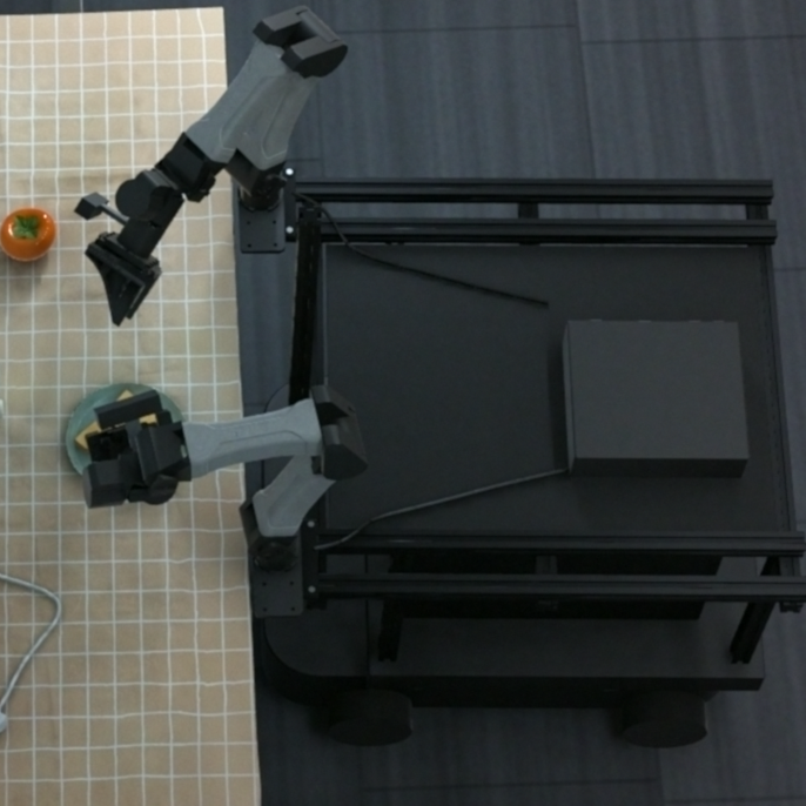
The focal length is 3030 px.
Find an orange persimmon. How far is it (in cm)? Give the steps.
Pixel: (38, 237)
Edges: (27, 208), (27, 260)
Size in the image = 260 - 208 = 52 px
Actual size ≈ 8.1 cm
Depth = focal length × actual size / size in the image = 3030 × 8.1 / 52 = 472.0 cm
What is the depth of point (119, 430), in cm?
418.1
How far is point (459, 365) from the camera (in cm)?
462.6
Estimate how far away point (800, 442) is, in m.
5.358
